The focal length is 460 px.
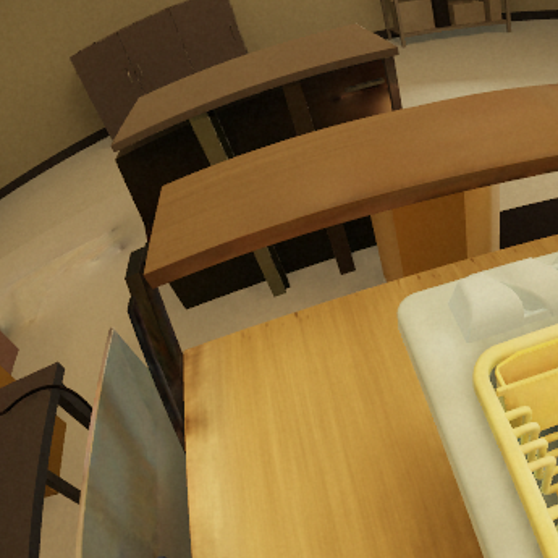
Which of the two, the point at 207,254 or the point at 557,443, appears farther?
the point at 207,254

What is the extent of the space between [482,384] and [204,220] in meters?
0.268

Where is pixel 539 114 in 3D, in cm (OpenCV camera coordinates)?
(23.3, -16.7, 36.4)

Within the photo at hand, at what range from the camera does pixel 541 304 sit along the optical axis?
19.7cm

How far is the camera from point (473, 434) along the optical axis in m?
0.169

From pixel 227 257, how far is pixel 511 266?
0.211m

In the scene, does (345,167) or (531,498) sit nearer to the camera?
(531,498)

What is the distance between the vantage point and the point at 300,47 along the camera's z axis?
1309 mm

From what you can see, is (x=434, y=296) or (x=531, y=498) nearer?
(x=531, y=498)

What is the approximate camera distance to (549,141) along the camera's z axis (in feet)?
1.064

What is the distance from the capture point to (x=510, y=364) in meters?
0.183

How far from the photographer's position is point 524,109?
377 millimetres

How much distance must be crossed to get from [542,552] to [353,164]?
318mm

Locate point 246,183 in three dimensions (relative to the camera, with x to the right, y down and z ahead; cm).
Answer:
(-3.0, -8.5, 40.4)

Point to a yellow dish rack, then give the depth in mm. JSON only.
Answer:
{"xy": [542, 364], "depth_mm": 186}

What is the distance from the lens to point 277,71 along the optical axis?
1.143 meters

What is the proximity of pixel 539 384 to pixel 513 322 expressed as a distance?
0.120 feet

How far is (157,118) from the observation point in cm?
116.9
